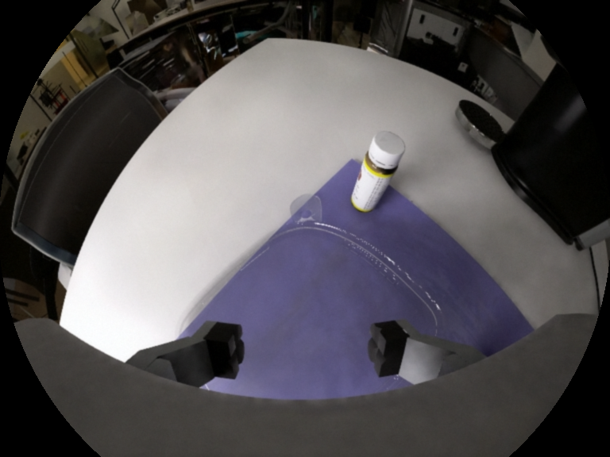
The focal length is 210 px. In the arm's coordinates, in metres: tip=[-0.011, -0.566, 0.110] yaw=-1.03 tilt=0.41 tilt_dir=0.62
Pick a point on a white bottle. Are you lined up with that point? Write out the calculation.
White bottle: pixel (363, 201)
Spot straight below the gripper: (307, 328)
Offset right in the picture ≈ 0.046 m
Offset up in the picture ≈ 0.094 m
Picture right, in the arm's axes = (cos(yaw), sin(yaw)) = (cos(-1.03), sin(-1.03)) = (0.515, -0.857)
Picture up, in the arm's axes = (-sin(yaw), cos(yaw)) = (0.857, 0.515)
Move = offset right · picture right + offset up · picture up = 0.046 · (0.515, -0.857) + 0.094 · (0.857, 0.515) = (0.104, 0.009) m
Goal = tip + move = (-0.011, -0.566) + (0.104, 0.009) = (0.093, -0.557) m
Distance to move = √(0.104² + 0.009²) = 0.104 m
Lined up (within 0.02 m)? 0.104 ≥ 0.02, so no
